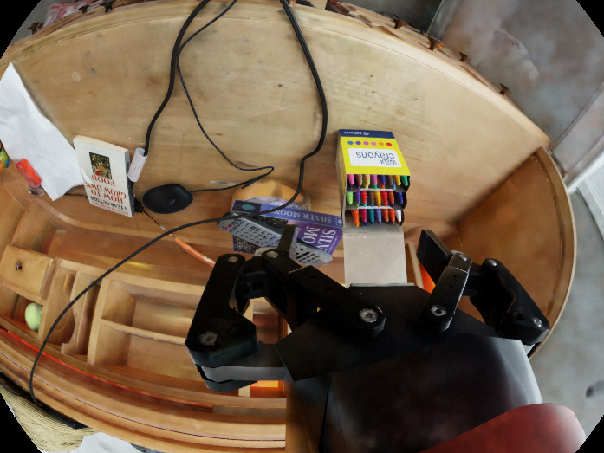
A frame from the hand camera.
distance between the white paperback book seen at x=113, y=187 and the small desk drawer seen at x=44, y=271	24 centimetres
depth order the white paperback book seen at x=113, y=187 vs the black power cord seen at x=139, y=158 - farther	the white paperback book
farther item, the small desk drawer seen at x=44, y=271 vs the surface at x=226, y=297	the small desk drawer seen at x=44, y=271
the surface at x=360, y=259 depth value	26 centimetres
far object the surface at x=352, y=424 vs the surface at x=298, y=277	the surface at x=298, y=277
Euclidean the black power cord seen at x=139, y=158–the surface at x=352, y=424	37 centimetres
